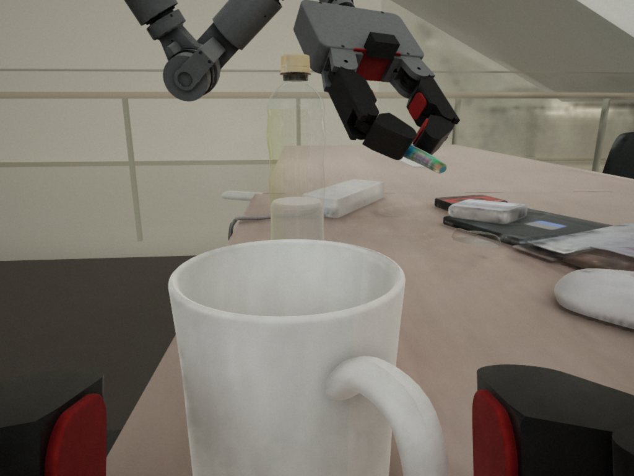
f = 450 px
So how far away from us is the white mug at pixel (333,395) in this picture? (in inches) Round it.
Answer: 5 inches.
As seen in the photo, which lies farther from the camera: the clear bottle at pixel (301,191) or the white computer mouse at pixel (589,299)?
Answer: The clear bottle.
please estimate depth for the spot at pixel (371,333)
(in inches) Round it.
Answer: 6 inches.
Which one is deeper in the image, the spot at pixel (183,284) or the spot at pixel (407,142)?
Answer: The spot at pixel (407,142).
